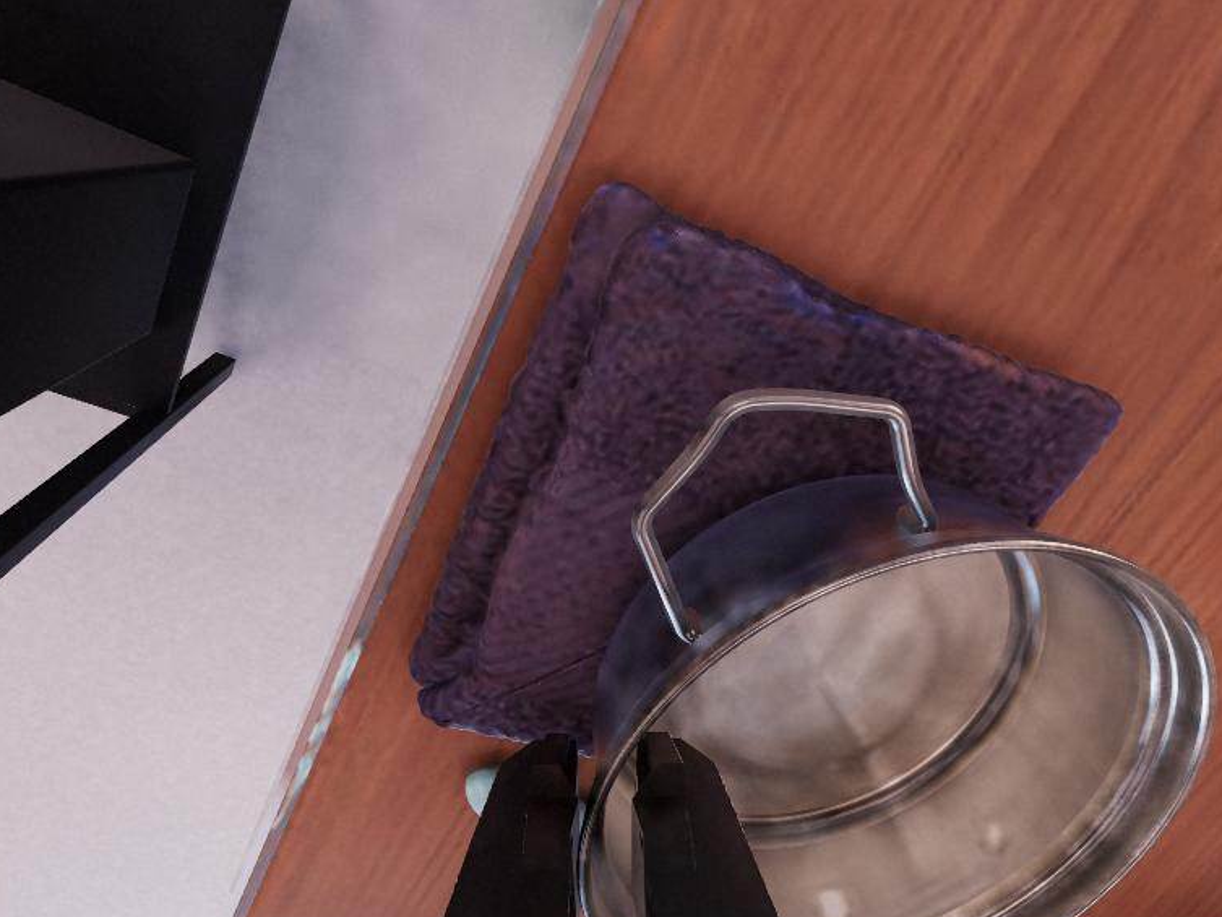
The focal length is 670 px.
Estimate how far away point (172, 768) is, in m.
1.037
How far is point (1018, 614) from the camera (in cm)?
13.0
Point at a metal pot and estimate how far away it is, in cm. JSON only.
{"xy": [901, 805], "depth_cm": 14.2}
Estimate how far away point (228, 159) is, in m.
0.588
